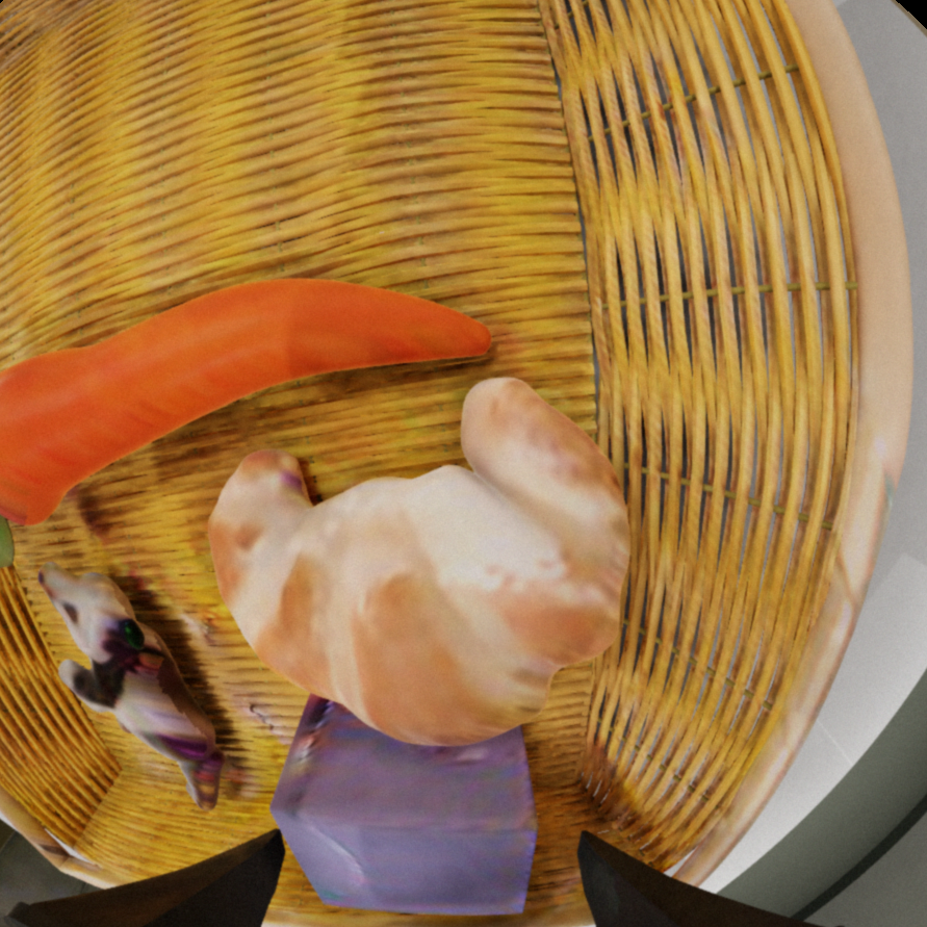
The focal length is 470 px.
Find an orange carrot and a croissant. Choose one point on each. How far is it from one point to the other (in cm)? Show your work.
Orange carrot: at (52, 416), depth ≈ 8.2 cm
Croissant: at (470, 562), depth ≈ 9.2 cm
Gap in the image plane ≈ 10.3 cm
Depth gap = 9.2 − 8.2 = 1.0 cm
Distance = √(gap in the image plane² + depth gap²) = √(10.3² + 1.0²) = 10.3 cm
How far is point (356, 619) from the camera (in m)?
0.09
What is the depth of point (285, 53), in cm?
8.0
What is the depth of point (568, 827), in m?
0.15
